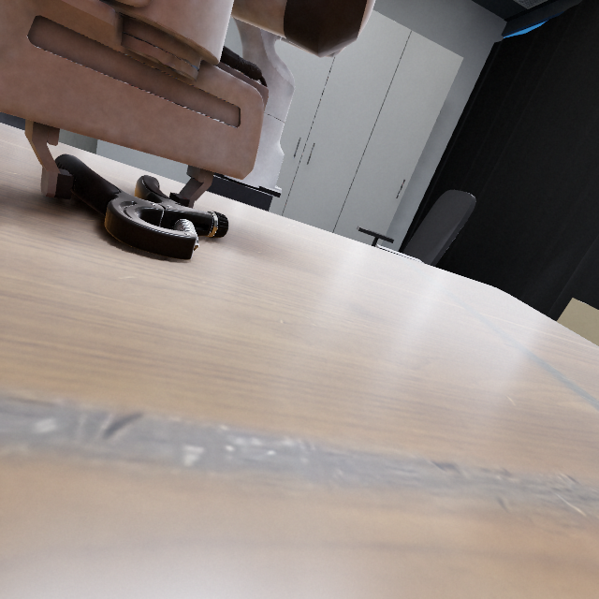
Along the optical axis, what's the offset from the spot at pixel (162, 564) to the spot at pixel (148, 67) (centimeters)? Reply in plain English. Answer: 16.6 centimetres, approximately.
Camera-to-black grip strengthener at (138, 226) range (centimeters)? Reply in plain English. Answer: Estimated at 21.5 centimetres.
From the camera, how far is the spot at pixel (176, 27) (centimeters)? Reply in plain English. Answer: It's roughly 21.6 centimetres from the lens.
